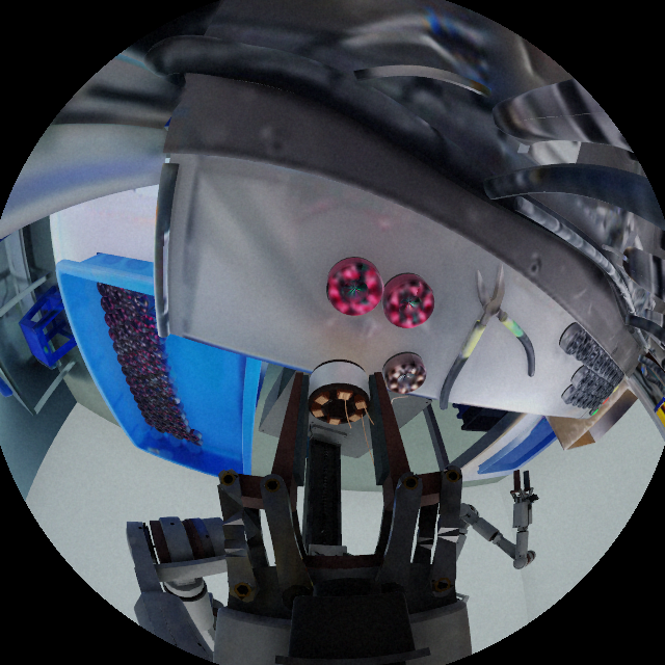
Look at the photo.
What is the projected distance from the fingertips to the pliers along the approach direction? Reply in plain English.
The approach depth from the fingertips to the pliers is about 4.3 cm.
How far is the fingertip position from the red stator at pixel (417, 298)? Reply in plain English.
Distance from the fingertips to the red stator at pixel (417, 298): 7.6 cm.
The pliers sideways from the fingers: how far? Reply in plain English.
The horizontal offset in the image from the tool tip to the pliers is 11.8 cm right.
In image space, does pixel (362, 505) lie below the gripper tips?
Yes.
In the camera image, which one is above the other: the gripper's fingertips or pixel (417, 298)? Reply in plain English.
In the camera image, pixel (417, 298) is above the gripper's fingertips.
